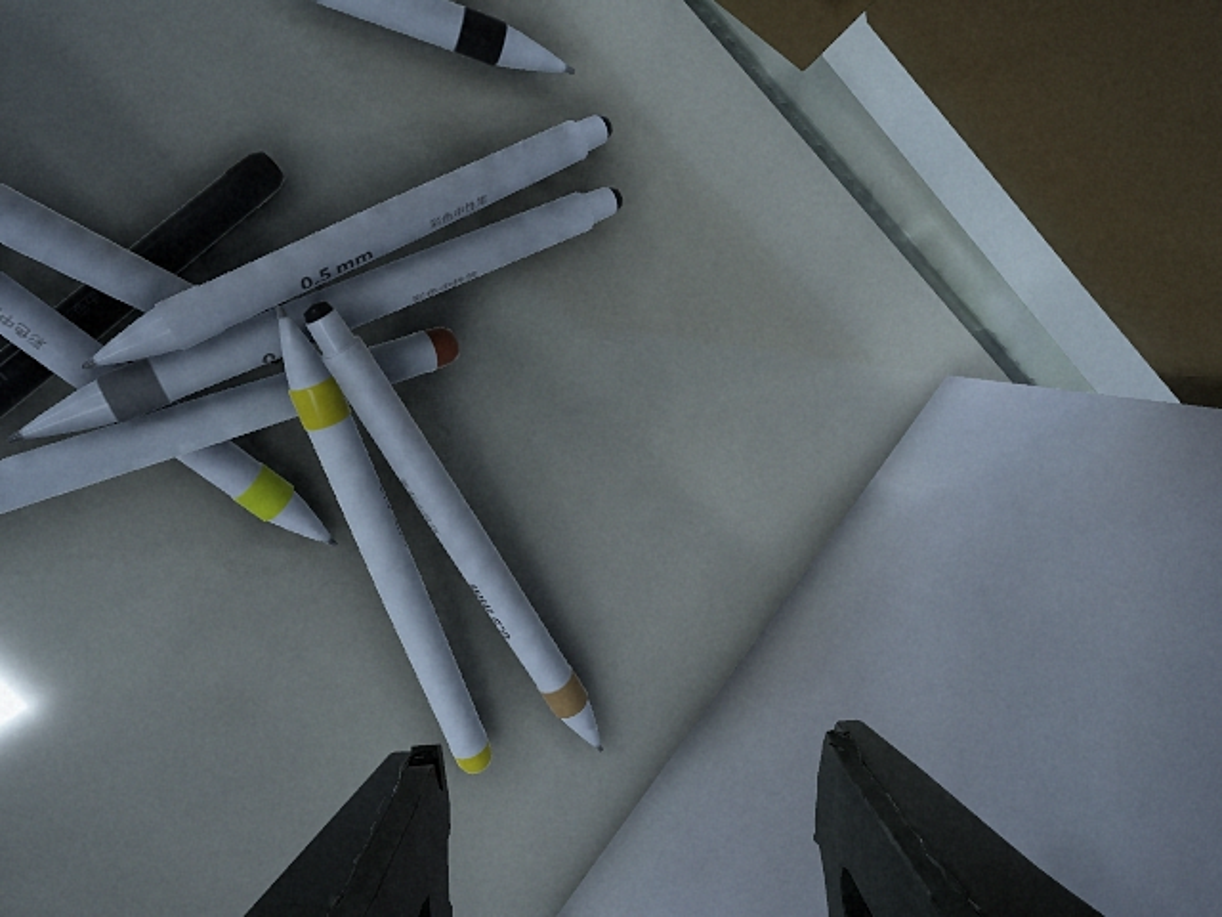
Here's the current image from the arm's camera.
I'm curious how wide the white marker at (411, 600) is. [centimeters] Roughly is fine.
1 centimeter or so.

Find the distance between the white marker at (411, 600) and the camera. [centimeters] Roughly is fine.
22 centimeters or so.

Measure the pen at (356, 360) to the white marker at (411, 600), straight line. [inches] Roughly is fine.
It's about 2 inches.

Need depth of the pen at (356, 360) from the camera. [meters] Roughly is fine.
0.19 meters, roughly.

